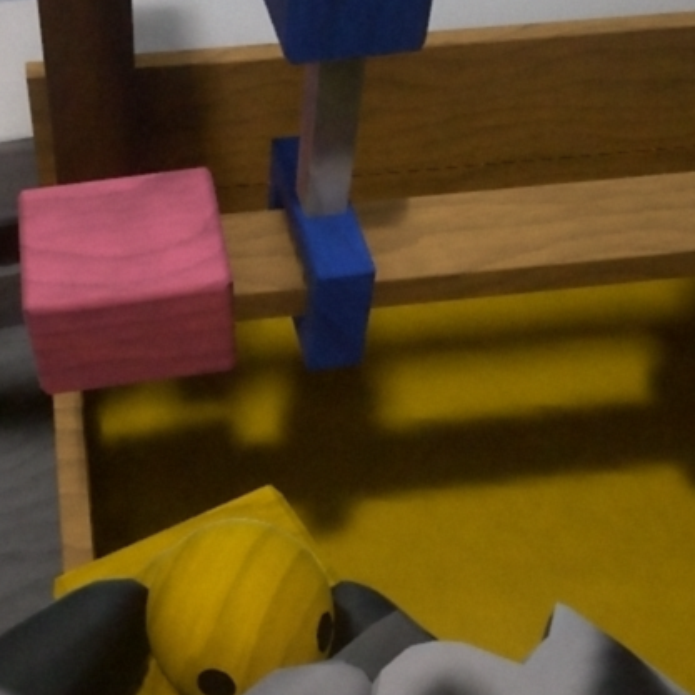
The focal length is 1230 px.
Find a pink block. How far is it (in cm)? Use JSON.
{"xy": [124, 275], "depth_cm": 16.2}
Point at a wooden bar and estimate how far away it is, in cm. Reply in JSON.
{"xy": [439, 249], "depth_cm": 17.5}
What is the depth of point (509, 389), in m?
0.27
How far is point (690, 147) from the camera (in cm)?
27.3
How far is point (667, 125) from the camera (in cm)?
26.7
